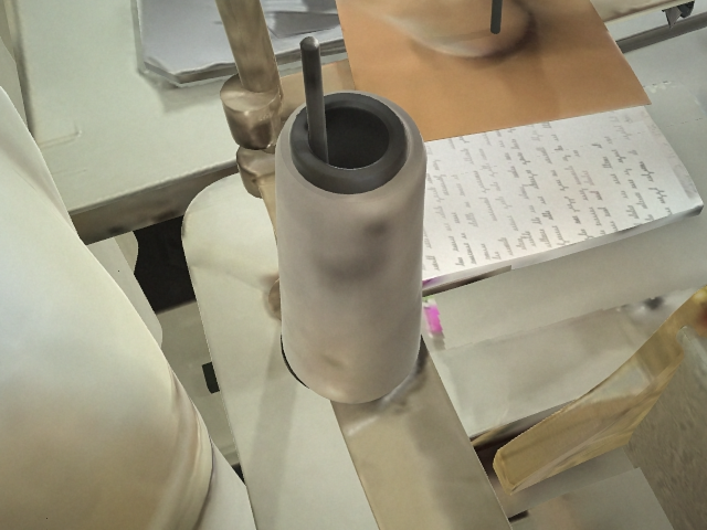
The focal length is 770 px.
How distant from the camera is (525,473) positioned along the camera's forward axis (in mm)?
370

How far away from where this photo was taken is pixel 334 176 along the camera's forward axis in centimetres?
18.7

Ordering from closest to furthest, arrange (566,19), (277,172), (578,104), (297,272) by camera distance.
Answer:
(277,172), (297,272), (578,104), (566,19)

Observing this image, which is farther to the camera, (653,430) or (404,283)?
(653,430)

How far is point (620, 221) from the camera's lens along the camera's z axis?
44.9 cm

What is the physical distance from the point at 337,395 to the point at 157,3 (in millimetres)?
428

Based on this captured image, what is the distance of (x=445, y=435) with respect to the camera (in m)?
0.270

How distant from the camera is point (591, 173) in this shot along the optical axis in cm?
46.8

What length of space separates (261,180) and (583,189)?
221 millimetres

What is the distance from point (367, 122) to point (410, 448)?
12.1cm

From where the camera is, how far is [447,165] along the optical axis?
0.478 m

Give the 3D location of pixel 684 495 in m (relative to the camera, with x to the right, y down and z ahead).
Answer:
(0.155, 0.108, 0.358)

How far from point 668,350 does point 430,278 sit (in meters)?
0.141

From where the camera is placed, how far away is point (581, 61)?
1.061 feet

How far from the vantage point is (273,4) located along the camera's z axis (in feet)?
1.863

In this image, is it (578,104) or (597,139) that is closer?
(578,104)

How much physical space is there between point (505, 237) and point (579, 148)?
8.4cm

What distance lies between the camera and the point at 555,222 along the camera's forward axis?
0.452 m

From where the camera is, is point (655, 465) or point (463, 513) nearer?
point (463, 513)

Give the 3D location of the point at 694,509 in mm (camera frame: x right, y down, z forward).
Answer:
(157, 113, 353)

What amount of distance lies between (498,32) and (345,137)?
153 mm

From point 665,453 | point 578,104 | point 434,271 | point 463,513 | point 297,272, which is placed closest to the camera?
point 297,272

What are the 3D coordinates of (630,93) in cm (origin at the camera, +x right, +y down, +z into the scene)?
(11.3, -7.0, 31.3)
